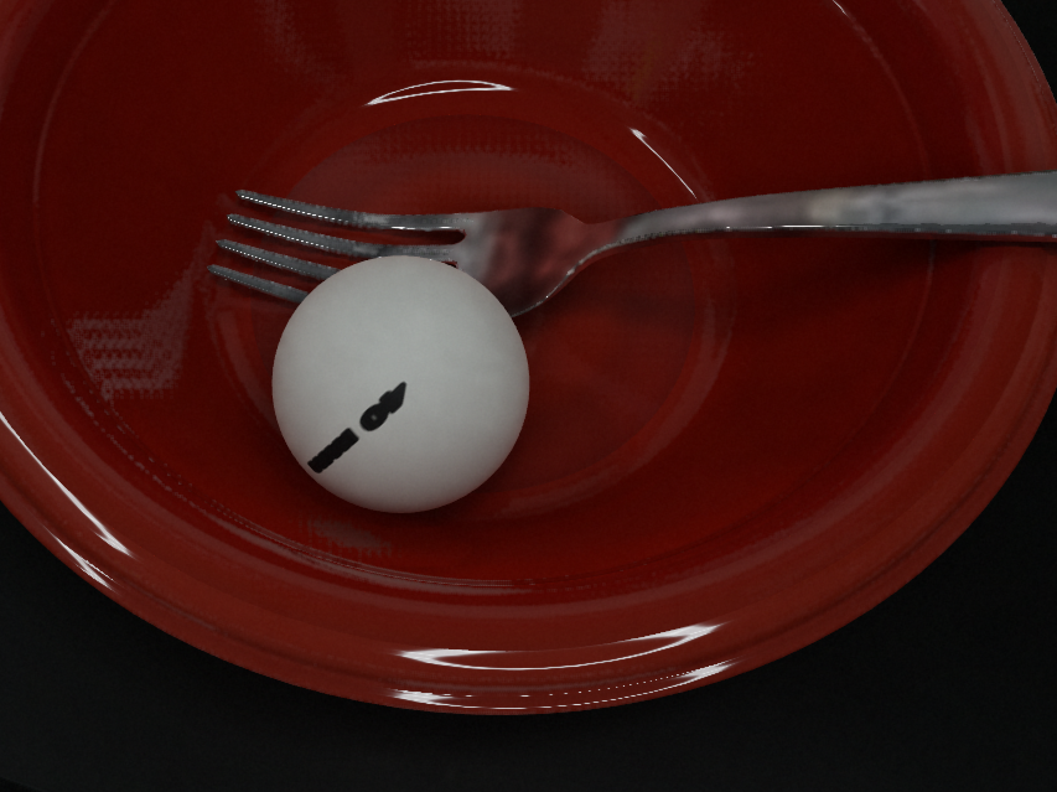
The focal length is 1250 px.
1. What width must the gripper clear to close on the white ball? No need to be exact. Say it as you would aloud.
four centimetres
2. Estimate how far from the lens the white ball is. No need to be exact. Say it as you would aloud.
eighteen centimetres
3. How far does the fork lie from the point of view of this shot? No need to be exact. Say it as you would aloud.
seventeen centimetres
